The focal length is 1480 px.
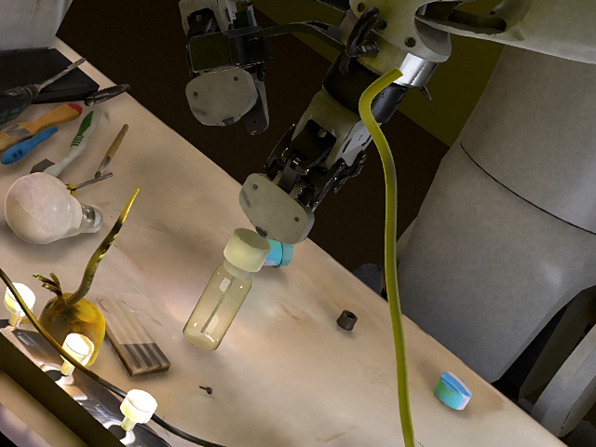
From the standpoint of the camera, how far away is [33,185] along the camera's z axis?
1.160m

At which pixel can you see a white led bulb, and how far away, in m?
[48, 220], 1.159 m

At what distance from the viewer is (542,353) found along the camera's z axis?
58.51 inches

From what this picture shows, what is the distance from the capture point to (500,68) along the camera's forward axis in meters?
1.471

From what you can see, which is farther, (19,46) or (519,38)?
(19,46)

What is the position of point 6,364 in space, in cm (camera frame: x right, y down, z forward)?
(-20.0, 9.7, 101.3)

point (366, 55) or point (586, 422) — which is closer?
point (366, 55)

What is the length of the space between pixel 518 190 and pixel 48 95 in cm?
45.6

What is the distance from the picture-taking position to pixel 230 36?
1073 mm

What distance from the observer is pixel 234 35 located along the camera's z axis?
1.078 m

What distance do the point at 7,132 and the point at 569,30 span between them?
52.1 cm

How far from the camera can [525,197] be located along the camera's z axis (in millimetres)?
1422

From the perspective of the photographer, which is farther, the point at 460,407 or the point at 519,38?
the point at 460,407

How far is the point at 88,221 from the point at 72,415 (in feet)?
0.879

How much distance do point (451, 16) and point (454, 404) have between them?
0.376 metres

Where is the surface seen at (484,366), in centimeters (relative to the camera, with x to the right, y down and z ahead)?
(18.4, 14.1, 146.1)

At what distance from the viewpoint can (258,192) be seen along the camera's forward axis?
1088 millimetres

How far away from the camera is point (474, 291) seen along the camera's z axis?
4.743ft
